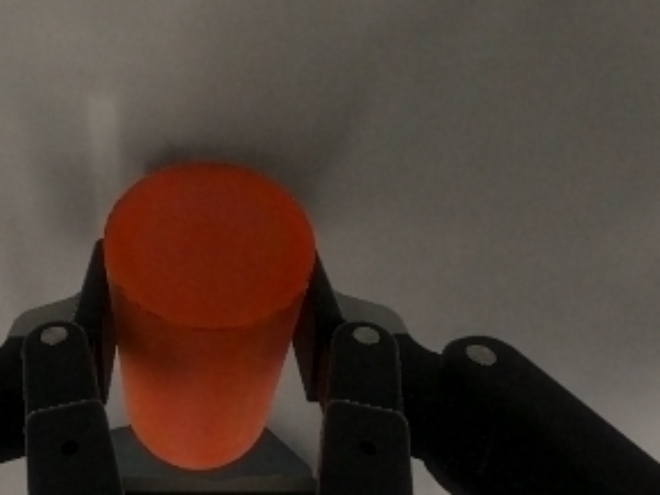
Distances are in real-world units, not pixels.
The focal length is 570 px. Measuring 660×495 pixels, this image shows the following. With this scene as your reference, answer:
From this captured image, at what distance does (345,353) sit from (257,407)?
0.169 ft

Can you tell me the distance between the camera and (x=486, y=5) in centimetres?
12.7

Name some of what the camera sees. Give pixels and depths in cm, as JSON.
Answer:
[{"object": "orange cylinder", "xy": [168, 266], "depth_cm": 11.4}]

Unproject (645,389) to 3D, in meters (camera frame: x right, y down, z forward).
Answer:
(0.121, 0.054, 0.284)

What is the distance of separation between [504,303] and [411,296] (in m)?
0.032

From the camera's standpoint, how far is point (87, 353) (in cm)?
9.8

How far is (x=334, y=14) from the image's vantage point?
12.2 cm

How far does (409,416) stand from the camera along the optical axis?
11.4 cm

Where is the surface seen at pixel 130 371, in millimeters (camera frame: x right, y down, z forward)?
(-49, 30, 136)

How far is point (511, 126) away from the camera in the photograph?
0.156 meters

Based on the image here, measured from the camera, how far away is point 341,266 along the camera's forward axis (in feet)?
0.632

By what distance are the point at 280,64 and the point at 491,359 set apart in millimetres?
73

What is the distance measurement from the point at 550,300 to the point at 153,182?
150 mm

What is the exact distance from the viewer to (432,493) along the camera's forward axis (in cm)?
37.1

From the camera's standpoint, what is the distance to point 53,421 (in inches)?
3.11
